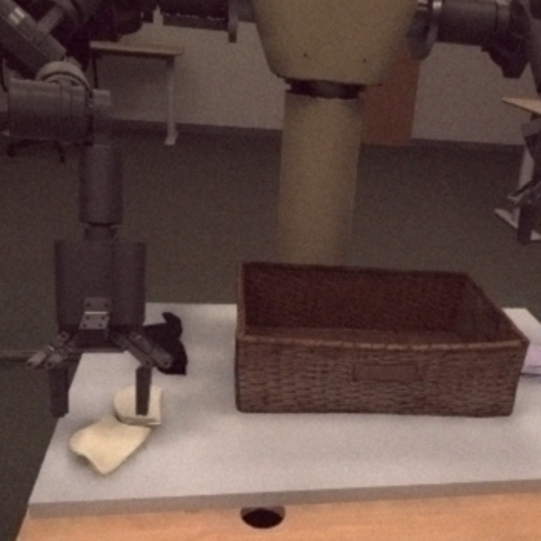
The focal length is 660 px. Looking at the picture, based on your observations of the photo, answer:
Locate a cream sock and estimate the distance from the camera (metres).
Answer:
[109,452], 0.773 metres

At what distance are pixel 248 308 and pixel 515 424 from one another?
18.04 inches

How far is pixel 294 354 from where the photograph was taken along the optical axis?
830 millimetres

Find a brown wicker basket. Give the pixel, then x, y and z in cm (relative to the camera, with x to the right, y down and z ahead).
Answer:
(378, 323), at (18.5, 9.0, 110.2)

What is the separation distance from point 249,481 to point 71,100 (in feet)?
1.497

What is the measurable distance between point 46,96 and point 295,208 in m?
0.674

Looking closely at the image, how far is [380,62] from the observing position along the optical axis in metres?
1.219

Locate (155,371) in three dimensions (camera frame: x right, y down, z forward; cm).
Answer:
(-16.1, 14.5, 96.9)

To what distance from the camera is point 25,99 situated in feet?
2.379

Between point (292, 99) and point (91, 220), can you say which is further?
point (292, 99)

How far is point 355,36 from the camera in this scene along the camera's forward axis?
1.192 metres

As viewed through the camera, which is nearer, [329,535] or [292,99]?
[329,535]

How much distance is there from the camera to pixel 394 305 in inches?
42.85

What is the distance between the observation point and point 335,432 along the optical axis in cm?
83.7

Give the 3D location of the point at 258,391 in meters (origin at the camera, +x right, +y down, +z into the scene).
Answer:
(-0.013, 0.156, 0.854)

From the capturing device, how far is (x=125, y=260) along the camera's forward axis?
2.490 ft

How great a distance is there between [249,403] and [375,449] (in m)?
0.175

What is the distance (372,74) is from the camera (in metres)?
1.225
